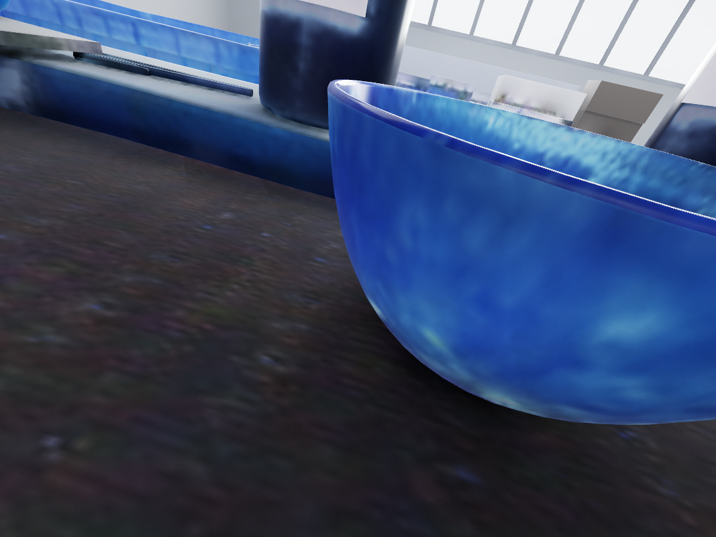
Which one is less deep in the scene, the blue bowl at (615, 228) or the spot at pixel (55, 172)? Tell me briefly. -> the blue bowl at (615, 228)
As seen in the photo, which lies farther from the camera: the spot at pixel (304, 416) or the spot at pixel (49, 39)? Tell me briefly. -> It would be the spot at pixel (49, 39).
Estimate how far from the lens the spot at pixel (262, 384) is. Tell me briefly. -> About 7.1 cm from the camera.
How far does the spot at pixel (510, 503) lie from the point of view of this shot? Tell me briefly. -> I'd estimate 6.0 cm.
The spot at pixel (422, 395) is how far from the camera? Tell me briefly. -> Its depth is about 7.7 cm.
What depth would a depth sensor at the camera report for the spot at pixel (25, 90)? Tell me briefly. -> That's 18.0 cm.
